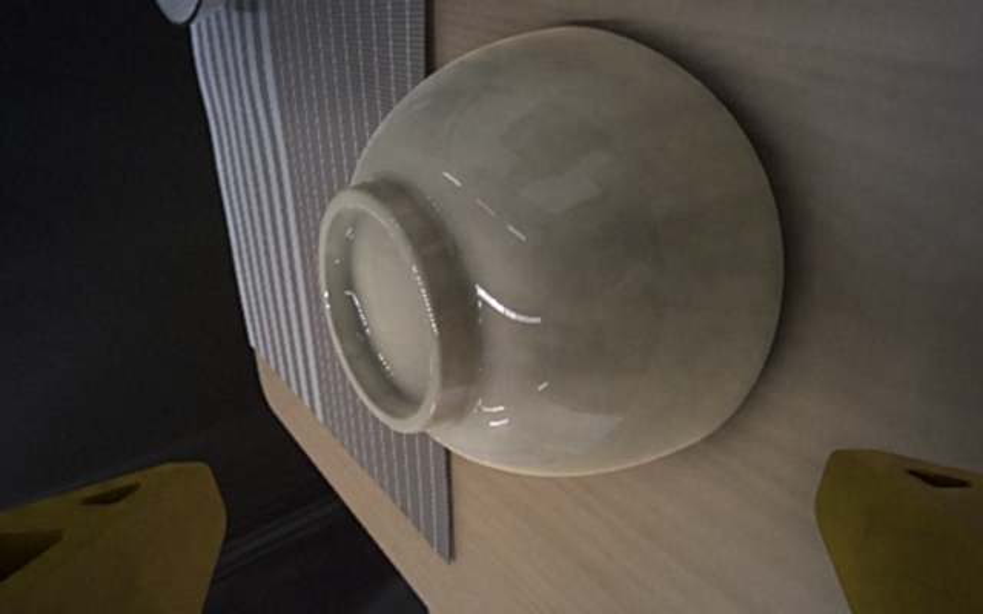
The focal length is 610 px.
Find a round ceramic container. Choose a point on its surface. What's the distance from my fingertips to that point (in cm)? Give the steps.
Where the fingertips would meet: at (517, 483), depth ≈ 9.3 cm
Round ceramic container: at (496, 269), depth ≈ 11.4 cm
Ahead = object depth − fingertip depth = 11.4 − 9.3 = 2.1 cm
Right of the fingertips ≈ -0.3 cm
Down from the fingertips ≈ -3.4 cm
Distance = √(ahead² + right² + down²) = √(2.1² + (-0.3)² + (-3.4)²) = 4.0 cm
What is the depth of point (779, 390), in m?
0.14
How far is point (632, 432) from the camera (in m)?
0.13
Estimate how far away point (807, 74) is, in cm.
11.4
